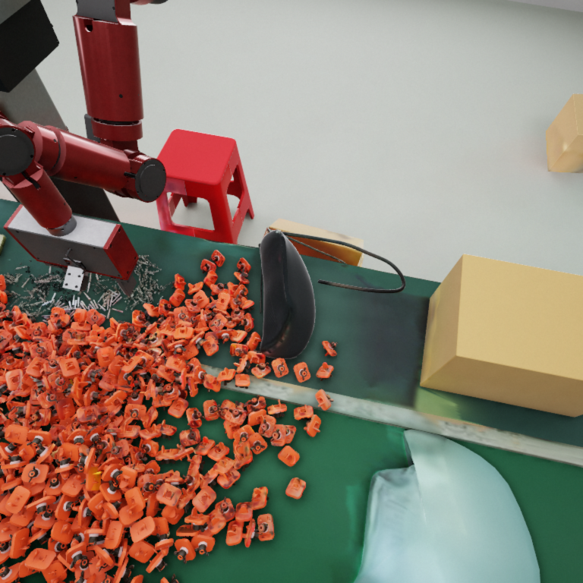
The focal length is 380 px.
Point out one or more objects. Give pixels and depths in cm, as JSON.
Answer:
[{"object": "carton", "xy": [534, 342], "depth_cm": 61.7}, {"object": "worn rail", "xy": [537, 444], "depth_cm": 70.1}]

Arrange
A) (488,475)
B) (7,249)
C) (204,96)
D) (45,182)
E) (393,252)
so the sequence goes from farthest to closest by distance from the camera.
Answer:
(204,96), (393,252), (7,249), (488,475), (45,182)

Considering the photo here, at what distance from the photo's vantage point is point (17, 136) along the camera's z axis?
0.397 metres

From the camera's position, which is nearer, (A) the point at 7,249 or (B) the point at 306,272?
(B) the point at 306,272

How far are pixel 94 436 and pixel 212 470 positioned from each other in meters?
0.205

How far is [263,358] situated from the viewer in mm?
736

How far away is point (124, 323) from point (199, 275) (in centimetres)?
18.6

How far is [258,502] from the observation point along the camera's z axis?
62.0 cm

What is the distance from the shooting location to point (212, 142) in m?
1.478

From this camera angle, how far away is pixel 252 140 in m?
2.202

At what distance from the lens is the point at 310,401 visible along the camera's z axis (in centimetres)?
72.1

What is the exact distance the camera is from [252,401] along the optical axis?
69.8 centimetres

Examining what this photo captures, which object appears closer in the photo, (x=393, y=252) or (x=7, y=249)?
(x=7, y=249)

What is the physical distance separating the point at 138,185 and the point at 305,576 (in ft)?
2.256

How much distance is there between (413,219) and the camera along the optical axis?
195.1cm

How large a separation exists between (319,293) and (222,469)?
0.403 metres

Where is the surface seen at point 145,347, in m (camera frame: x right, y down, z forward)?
(-0.282, 0.108, 0.725)

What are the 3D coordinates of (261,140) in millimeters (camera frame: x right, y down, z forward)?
(-175, -882, 2203)
